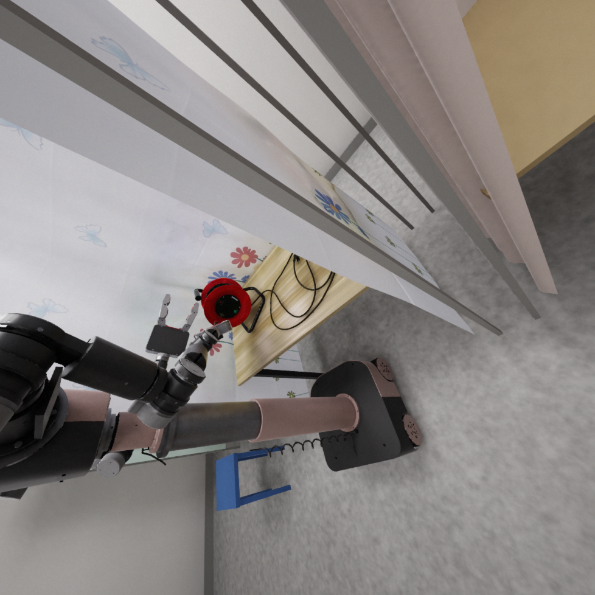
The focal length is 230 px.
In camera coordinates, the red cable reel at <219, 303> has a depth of 116.4 centimeters.
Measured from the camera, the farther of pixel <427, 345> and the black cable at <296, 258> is pixel <427, 345>.
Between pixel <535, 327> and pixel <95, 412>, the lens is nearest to pixel <95, 412>.
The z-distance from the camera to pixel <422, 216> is 148.6 centimeters.
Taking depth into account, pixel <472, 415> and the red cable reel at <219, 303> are 129.9 centimeters apart.
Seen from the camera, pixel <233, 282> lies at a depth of 130.1 centimeters.
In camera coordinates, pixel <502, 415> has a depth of 99.0 centimeters.
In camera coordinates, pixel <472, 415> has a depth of 106.1 centimeters.
